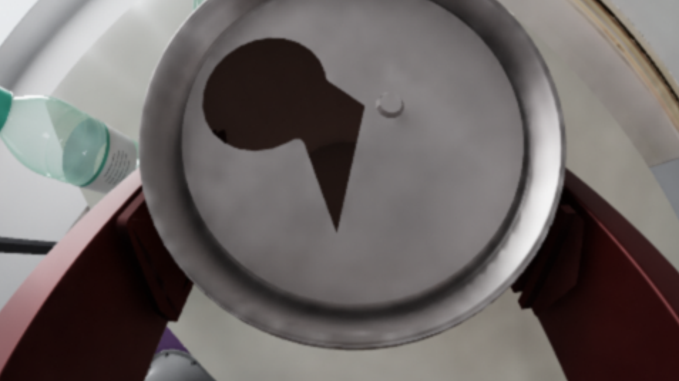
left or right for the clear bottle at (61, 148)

left

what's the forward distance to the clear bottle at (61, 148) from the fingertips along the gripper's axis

9.4 centimeters

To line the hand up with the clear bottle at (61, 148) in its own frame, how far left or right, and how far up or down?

21.3 centimeters left and 2.4 centimeters down

